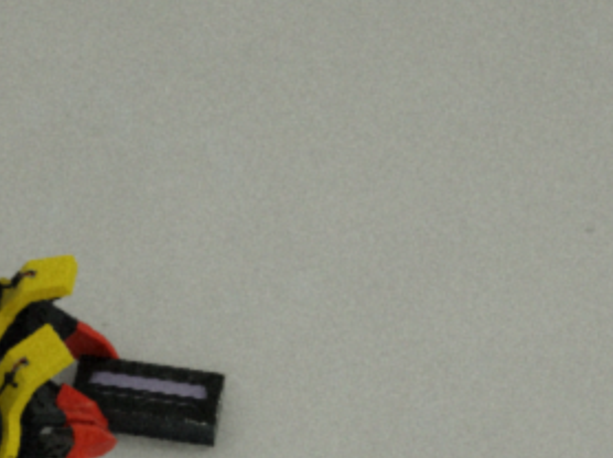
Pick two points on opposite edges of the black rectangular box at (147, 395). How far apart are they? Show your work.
Actual size ≈ 5.8 cm
Endpoints: (142, 435), (152, 363)
Apparent size = sqrt((152 - 142)^2 + (435 - 363)^2) = 73 px
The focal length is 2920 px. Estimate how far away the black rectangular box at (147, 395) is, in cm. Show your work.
Depth = focal length * actual size / apparent size = 2920 * 5.8 / 73 = 232.0 cm
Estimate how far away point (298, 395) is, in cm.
223.5
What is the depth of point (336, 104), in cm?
246.2
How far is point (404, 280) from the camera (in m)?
2.322
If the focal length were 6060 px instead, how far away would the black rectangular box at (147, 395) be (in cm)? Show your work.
Depth = focal length * actual size / apparent size = 6060 * 5.8 / 73 = 481.5 cm
